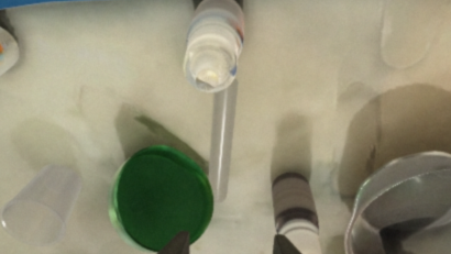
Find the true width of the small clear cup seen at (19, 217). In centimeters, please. ~3.1 cm
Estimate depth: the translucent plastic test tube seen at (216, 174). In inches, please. ~7.7 in
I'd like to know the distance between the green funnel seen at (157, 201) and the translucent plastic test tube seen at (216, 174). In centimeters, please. ~4.2 cm
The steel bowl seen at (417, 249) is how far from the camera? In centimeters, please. ~22.4 cm
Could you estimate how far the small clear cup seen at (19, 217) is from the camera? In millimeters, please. ~196 mm
